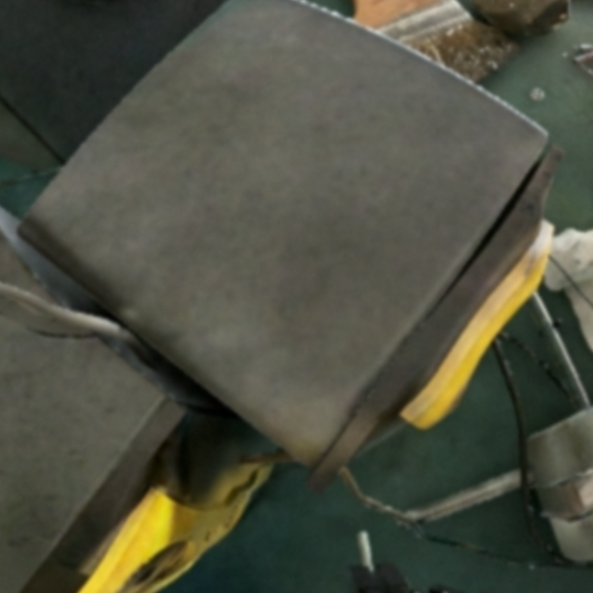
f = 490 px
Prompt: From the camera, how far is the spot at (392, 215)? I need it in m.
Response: roughly 0.113 m

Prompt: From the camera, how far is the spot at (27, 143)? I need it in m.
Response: roughly 0.262 m

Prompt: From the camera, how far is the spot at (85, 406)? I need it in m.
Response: roughly 0.106 m

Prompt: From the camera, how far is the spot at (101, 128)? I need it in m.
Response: roughly 0.126 m

